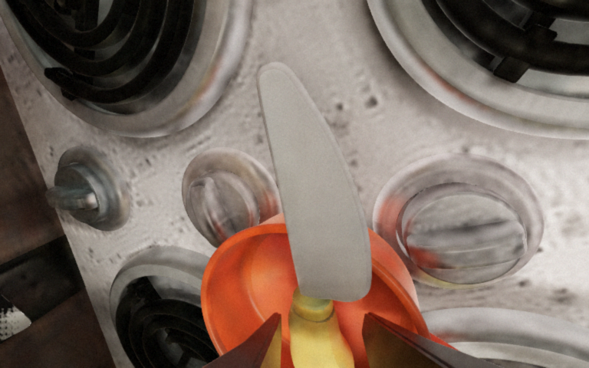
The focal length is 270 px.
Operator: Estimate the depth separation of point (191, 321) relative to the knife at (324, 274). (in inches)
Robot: 2.3 inches.
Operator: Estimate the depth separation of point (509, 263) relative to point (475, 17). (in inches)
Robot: 0.9 inches.
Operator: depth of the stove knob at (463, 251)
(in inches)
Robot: 3.2 inches.
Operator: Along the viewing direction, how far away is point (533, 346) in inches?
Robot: 3.6 inches.
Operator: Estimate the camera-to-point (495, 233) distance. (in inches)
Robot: 3.1 inches.
